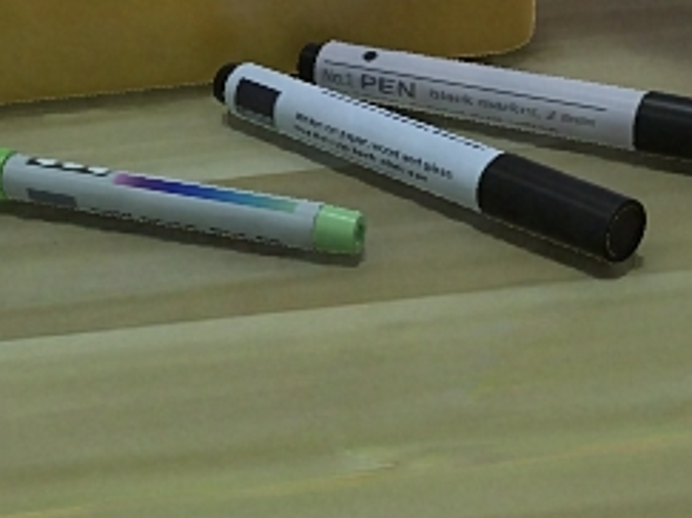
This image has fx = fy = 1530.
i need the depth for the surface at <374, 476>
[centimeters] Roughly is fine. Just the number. 29
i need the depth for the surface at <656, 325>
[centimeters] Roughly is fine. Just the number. 34
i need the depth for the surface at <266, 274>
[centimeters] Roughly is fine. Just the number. 36
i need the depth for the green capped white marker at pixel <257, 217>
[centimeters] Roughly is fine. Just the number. 37
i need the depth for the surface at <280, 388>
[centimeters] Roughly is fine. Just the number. 32
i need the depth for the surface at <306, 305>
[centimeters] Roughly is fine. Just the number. 35
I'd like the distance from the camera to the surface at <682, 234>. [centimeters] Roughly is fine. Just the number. 38
